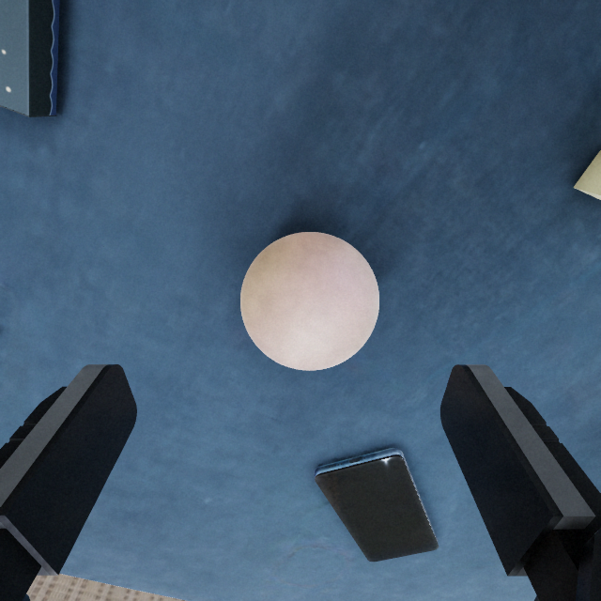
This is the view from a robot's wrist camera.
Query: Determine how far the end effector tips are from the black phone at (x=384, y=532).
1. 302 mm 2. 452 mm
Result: 1
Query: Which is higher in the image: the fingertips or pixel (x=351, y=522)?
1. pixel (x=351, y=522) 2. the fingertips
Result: 2
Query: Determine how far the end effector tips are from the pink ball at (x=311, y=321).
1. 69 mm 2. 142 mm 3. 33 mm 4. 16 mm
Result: 3
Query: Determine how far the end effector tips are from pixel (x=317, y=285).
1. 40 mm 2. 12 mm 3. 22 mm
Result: 1
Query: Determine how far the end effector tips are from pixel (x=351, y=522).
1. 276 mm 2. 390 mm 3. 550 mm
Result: 1
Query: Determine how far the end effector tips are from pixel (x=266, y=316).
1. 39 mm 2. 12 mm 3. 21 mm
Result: 1
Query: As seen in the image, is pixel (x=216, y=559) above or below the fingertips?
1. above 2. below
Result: 2
